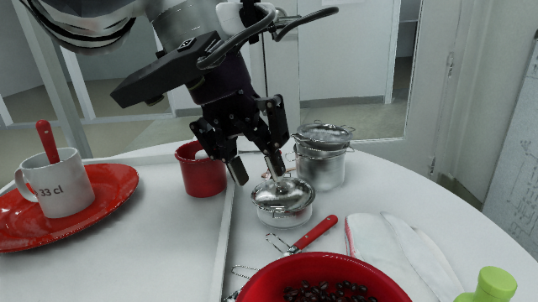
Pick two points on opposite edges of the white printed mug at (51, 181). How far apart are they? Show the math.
Actual span ≈ 12.2 cm
Edges: (41, 152), (65, 216)
Apparent span = √((65 − 41)² + (216 − 152)²) = 68 px
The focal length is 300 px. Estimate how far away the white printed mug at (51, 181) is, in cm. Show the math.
Depth = focal length × actual span ÷ apparent span = 300 × 12.2 ÷ 68 = 53.8 cm
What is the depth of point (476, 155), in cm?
149.4
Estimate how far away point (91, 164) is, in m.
0.658
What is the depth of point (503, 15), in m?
1.258
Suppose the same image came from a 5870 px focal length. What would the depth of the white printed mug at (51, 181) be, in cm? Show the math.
Depth = focal length × actual span ÷ apparent span = 5870 × 12.2 ÷ 68 = 1053.1 cm
